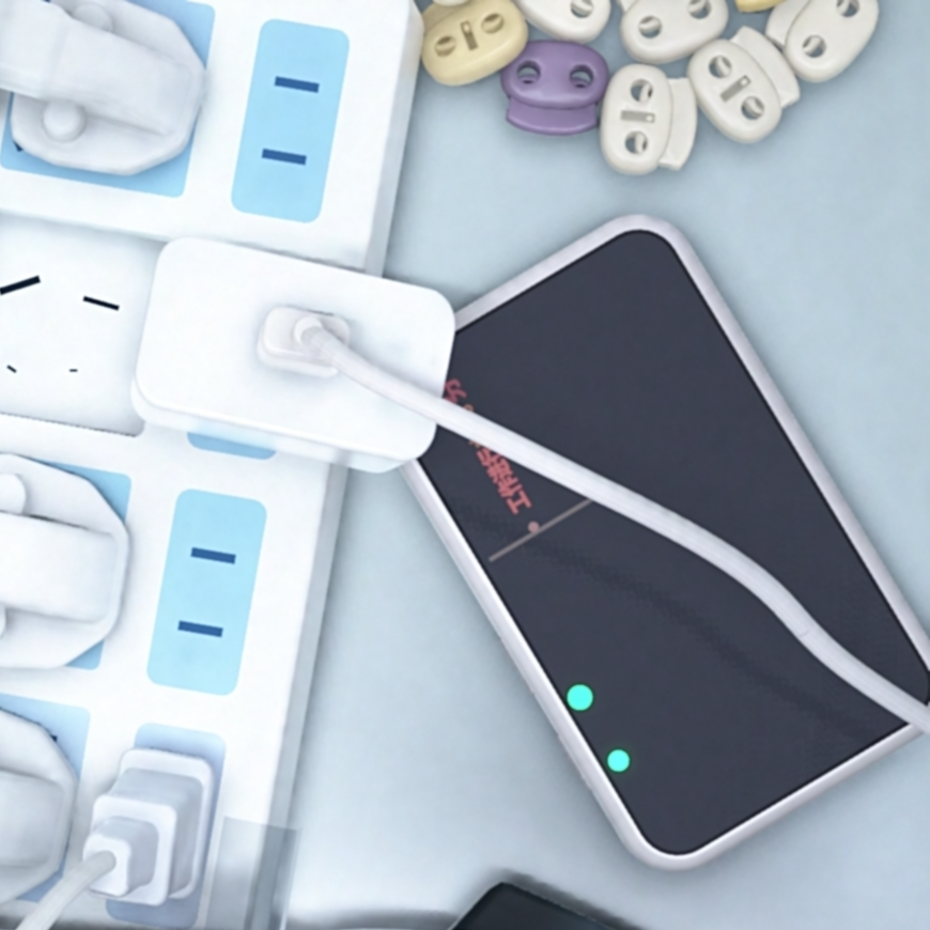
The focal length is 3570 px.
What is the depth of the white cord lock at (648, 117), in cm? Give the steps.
Real span ≈ 1.9 cm
Endpoints: (641, 173), (656, 67)
Apparent span = sqrt((656 - 641)^2 + (173 - 67)^2) = 107 px
Distance from the camera = focal length * real span / apparent span = 3570 * 1.9 / 107 = 63.4 cm
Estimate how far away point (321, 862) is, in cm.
63.9
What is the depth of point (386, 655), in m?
0.64
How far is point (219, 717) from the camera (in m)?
0.61
